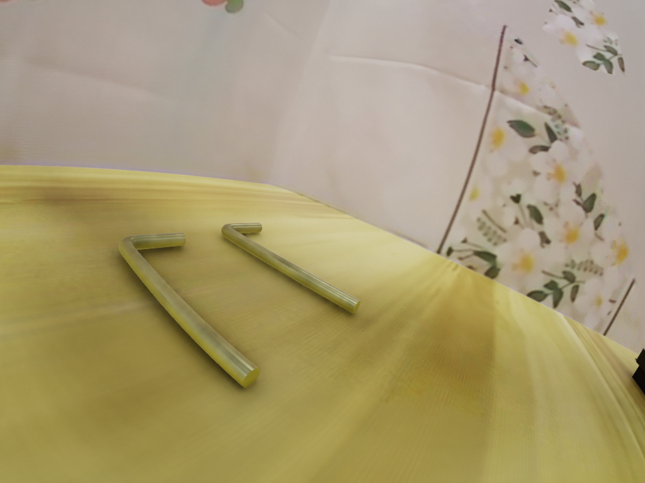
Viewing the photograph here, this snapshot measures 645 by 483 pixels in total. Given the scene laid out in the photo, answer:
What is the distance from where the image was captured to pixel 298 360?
6.9 centimetres

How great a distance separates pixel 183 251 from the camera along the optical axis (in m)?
0.104

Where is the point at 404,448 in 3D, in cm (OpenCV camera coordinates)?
(1.7, 4.3, 4.9)

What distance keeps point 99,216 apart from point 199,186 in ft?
0.404

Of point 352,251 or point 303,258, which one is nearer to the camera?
point 303,258

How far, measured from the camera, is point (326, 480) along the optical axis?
3.8 centimetres

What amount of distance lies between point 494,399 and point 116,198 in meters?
0.190

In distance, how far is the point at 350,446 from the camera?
1.85 inches

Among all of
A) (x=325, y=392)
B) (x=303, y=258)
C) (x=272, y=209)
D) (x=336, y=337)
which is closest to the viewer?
(x=325, y=392)

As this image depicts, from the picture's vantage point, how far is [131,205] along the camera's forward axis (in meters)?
0.130

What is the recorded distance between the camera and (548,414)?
2.55 inches

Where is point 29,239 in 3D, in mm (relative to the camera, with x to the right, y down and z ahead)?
(-100, -1, 65)

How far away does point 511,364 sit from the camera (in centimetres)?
9.4

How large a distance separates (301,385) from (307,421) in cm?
1.0

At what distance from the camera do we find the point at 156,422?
1.49 inches

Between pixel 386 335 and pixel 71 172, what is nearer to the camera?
pixel 386 335

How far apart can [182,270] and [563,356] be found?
185mm
